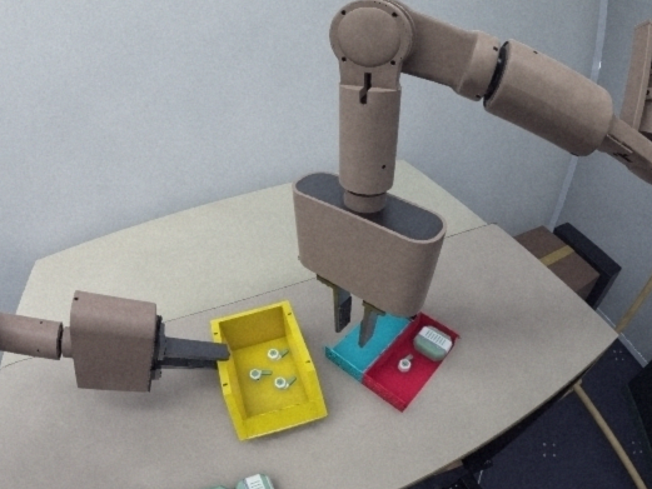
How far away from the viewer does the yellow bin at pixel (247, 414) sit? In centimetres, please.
Approximately 41.4 centimetres

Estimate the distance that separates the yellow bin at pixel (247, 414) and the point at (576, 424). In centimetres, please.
Approximately 139.0 centimetres

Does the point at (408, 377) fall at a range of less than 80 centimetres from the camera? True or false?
True

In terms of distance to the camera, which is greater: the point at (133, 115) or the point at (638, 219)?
The point at (638, 219)

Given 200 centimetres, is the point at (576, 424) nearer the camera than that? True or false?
True

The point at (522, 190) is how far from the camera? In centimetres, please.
Approximately 135.8 centimetres

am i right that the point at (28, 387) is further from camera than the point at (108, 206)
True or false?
False

